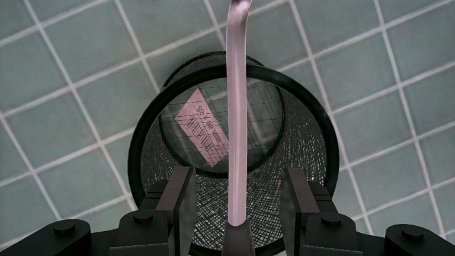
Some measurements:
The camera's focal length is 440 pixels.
Can you confirm the black mesh pen holder at pixel (204, 140) lies to the right of the end effector? Reply YES or NO.
Answer:
NO
What about the surface at (240, 115), within 7.4 cm of the jaw tips? Reply YES or NO.
Answer:
YES
fingertips to the surface at (355, 221) under 40 cm? Reply YES or NO.
Answer:
YES
lateral/vertical alignment correction for the surface at (298, 64)
(Unit: centimeters)
Answer:
3.6 cm right; 2.9 cm up
Tool tip moves 30 cm along its heading. Still short of the black mesh pen holder at pixel (204, 140) afterwards? Reply YES or NO.
Answer:
NO
